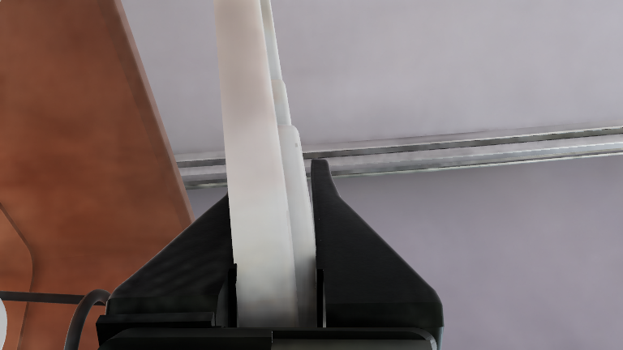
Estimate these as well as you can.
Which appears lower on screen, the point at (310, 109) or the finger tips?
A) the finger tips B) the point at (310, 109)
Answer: A) the finger tips
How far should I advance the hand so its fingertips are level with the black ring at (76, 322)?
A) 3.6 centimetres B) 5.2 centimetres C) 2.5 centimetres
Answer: B) 5.2 centimetres
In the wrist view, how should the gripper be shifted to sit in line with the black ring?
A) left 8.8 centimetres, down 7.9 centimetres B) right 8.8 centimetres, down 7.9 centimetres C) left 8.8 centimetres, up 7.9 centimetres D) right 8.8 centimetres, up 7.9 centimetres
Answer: A) left 8.8 centimetres, down 7.9 centimetres
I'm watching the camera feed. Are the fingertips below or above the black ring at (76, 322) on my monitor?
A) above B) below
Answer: A) above
